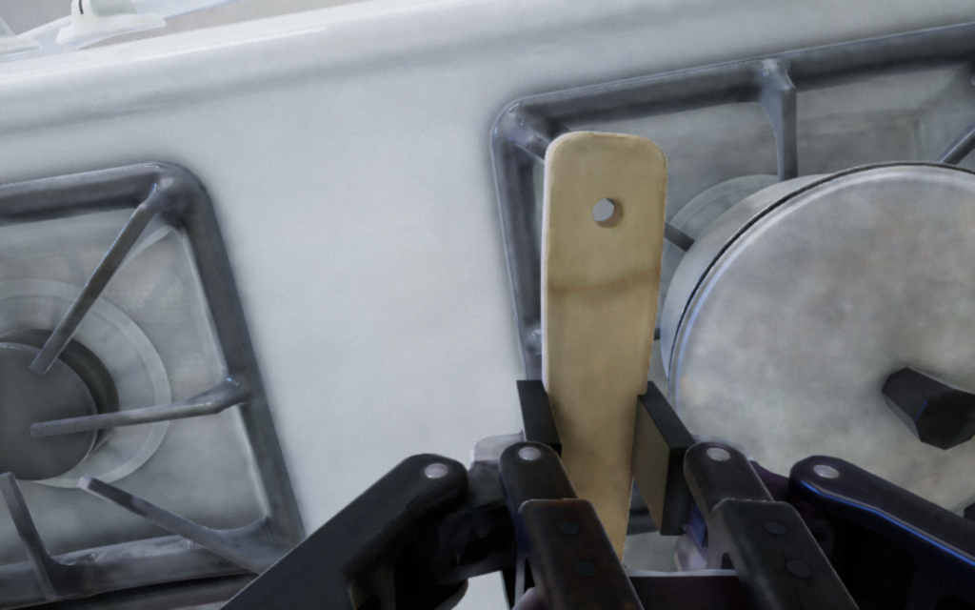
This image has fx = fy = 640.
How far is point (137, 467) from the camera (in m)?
0.391
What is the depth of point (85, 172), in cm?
31.2
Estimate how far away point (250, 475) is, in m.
0.390
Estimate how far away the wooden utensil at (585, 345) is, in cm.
15.7
